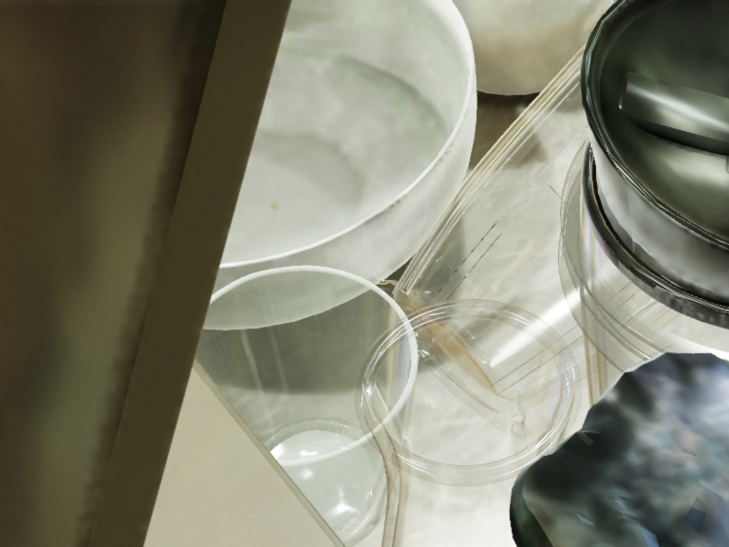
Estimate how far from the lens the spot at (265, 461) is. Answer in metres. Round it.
about 0.42 meters

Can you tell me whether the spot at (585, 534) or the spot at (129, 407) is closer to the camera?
the spot at (129, 407)

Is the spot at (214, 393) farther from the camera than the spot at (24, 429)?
yes

